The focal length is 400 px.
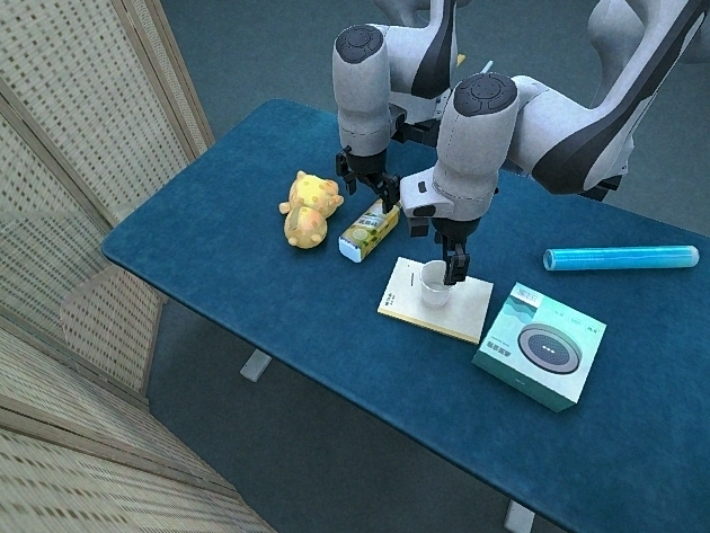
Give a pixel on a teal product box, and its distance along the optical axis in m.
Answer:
[540,340], 0.694 m

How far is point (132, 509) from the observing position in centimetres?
53.3

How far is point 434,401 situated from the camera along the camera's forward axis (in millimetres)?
722

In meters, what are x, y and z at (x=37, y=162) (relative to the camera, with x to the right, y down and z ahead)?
(-0.842, -0.275, 1.070)

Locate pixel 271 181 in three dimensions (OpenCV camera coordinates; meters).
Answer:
(-0.221, -0.223, 1.062)

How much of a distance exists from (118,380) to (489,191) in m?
1.328

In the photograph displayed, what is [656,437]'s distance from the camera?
67.3 cm

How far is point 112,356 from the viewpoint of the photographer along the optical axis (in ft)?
4.282

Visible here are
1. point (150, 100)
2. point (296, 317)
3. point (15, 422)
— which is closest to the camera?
point (15, 422)

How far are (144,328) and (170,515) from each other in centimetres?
104.4

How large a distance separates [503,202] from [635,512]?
0.651m

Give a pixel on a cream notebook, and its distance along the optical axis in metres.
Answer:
(455, 318), 0.805 metres

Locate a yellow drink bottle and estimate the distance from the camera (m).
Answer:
[353, 237], 0.868 m

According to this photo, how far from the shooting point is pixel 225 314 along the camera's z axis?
0.841 metres

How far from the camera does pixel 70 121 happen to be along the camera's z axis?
115.4 cm

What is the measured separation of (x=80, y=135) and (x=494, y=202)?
1195 mm

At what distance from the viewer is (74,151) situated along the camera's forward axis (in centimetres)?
118.7

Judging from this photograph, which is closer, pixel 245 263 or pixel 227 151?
pixel 245 263

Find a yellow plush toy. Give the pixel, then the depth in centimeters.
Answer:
(309, 206), 90.7 centimeters

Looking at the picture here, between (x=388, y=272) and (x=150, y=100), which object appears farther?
(x=150, y=100)

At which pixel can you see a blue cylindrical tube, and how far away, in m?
(558, 260), 0.833 m

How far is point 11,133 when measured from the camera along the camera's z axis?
99.4cm
